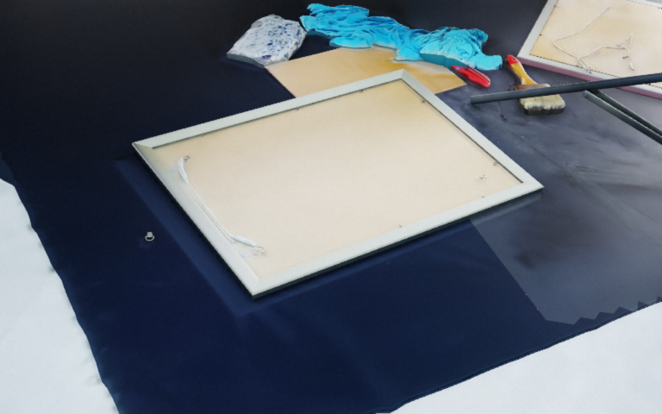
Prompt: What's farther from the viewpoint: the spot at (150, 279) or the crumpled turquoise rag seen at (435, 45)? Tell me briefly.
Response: The crumpled turquoise rag seen at (435, 45) is more distant.

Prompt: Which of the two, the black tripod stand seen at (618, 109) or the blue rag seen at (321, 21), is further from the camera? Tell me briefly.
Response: The blue rag is deeper.

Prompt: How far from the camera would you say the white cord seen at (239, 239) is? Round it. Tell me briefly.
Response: Roughly 1.5m.

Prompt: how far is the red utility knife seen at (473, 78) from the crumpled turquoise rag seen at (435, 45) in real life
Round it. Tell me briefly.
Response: Just about 0.1m.

